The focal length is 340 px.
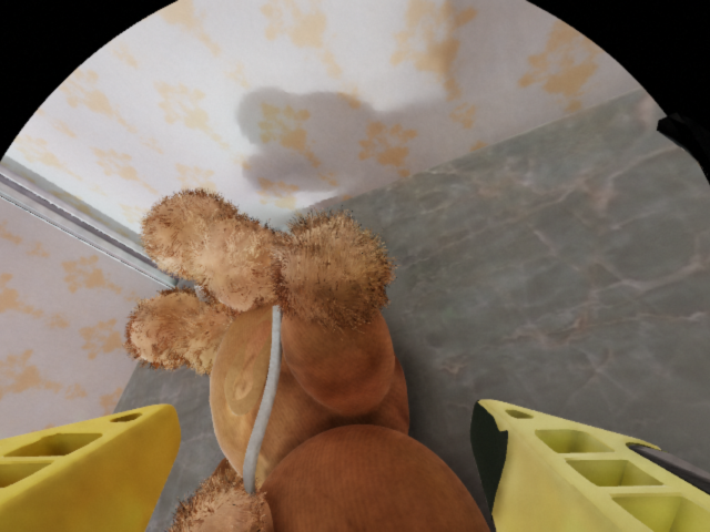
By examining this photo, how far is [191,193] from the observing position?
0.233 m

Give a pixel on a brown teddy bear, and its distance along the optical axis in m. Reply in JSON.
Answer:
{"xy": [282, 381], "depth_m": 0.173}

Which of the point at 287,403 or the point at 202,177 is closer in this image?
the point at 287,403

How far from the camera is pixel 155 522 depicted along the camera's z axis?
0.874 ft

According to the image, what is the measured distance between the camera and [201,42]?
0.865ft

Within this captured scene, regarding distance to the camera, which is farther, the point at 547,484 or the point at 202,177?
the point at 202,177

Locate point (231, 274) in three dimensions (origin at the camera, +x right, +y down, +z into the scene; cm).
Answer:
(-7.6, 0.5, 20.7)

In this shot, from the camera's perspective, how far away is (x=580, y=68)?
0.792 ft

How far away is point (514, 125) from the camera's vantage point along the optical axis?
28.4 centimetres

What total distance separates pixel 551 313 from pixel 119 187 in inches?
19.27

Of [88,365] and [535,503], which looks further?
[88,365]

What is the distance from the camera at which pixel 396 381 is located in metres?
0.178

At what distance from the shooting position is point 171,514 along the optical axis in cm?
26.1

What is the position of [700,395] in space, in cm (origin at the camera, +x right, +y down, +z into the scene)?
(13.6, 5.1, 13.7)

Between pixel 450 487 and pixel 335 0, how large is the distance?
0.282m

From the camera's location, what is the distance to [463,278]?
0.744 ft

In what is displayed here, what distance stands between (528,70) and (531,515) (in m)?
0.277

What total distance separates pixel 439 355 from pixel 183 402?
264mm
